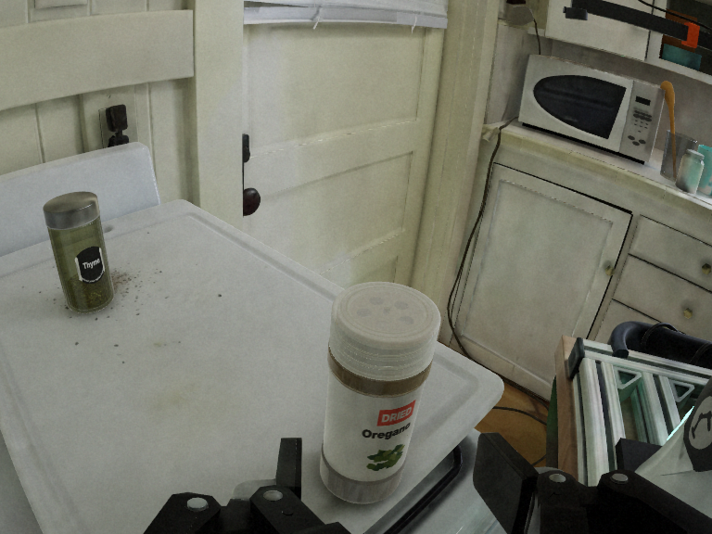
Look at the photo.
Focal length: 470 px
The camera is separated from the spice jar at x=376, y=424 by 18.9 cm.
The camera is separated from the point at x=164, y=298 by 36.6 cm.
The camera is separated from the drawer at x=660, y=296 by 123.9 cm.
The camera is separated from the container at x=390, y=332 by 17.2 cm.
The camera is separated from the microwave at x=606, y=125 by 132.6 cm.
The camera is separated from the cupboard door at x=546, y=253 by 147.4 cm.
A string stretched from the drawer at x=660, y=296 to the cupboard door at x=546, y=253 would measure 40.6 cm.
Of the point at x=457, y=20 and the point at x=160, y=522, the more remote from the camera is the point at x=457, y=20.
